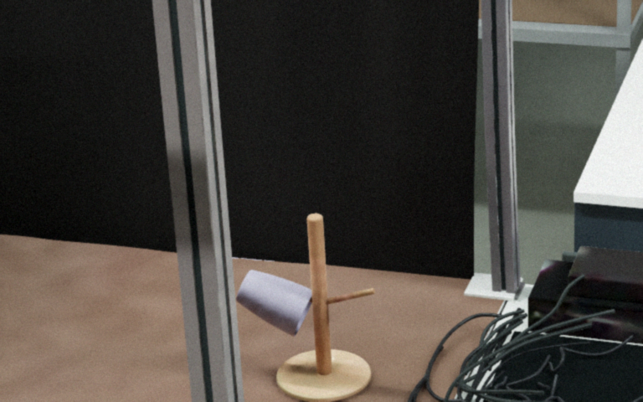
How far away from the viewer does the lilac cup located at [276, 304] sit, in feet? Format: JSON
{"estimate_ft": 8.6}

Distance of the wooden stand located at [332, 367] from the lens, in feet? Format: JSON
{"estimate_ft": 8.9}

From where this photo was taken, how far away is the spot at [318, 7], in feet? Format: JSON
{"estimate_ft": 9.3}

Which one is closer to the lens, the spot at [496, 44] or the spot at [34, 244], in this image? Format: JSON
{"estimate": "spot at [496, 44]"}

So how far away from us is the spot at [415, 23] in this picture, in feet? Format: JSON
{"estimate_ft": 9.1}

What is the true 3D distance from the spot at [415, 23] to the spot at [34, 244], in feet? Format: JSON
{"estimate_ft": 2.8}

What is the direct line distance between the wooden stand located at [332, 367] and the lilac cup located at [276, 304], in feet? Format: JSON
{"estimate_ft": 0.5}

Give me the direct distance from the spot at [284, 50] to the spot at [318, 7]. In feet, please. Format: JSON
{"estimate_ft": 0.3}

